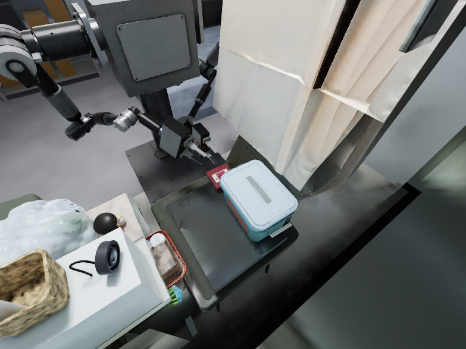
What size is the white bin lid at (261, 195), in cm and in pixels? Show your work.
Real size ≈ 26.1 cm
Opposite edges: (240, 165), (279, 220)
Apparent size = sqrt((279 - 240)^2 + (220 - 165)^2) = 67 px
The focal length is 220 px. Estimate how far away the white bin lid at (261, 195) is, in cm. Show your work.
Depth = focal length * real size / apparent size = 220 * 26.1 / 67 = 85.7 cm
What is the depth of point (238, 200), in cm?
77.2
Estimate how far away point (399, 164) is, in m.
1.621
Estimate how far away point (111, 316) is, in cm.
42.5
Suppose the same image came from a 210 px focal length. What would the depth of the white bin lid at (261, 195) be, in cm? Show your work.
Depth = focal length * real size / apparent size = 210 * 26.1 / 67 = 81.8 cm
